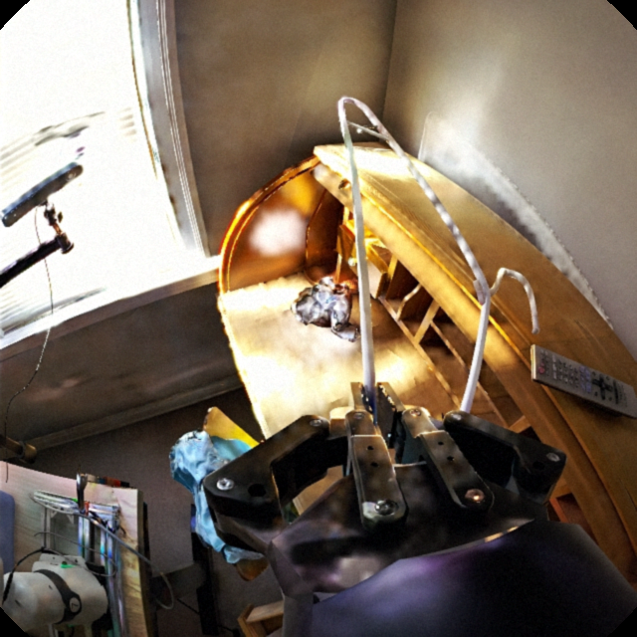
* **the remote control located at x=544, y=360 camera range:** 27.5cm
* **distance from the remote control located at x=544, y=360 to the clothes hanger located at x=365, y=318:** 26.4cm
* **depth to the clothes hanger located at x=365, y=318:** 17.2cm
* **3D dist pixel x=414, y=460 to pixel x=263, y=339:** 73.0cm
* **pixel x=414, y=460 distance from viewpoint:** 9.9cm
